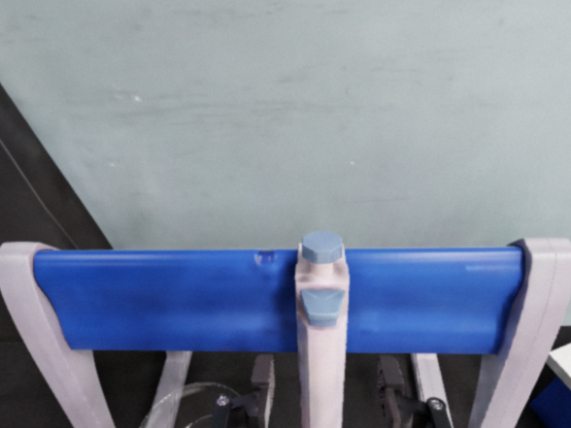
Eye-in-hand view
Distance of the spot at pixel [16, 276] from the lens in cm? 20.2 centimetres
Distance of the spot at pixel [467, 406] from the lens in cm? 37.9 centimetres
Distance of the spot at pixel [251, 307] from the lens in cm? 20.8 centimetres
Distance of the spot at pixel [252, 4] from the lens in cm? 45.8 centimetres
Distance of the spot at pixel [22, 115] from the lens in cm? 56.2 centimetres
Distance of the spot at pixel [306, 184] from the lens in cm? 65.8 centimetres
